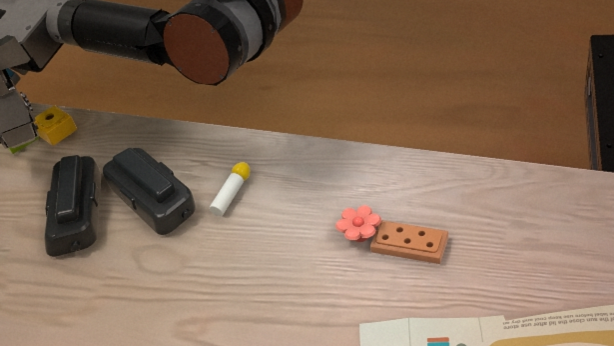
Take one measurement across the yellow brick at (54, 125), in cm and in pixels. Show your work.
Actual span ≈ 3.5 cm
Edges: (44, 110), (63, 138)
Span in the image = √((63 - 44)² + (138 - 110)²) = 34 px
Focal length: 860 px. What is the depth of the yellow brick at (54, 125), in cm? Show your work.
Depth = focal length · actual span / span in the image = 860 · 3.5 / 34 = 88.5 cm
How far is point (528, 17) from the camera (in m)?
2.191
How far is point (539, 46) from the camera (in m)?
2.110
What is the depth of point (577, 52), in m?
2.082
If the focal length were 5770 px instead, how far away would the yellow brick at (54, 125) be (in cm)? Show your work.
Depth = focal length · actual span / span in the image = 5770 · 3.5 / 34 = 594.0 cm
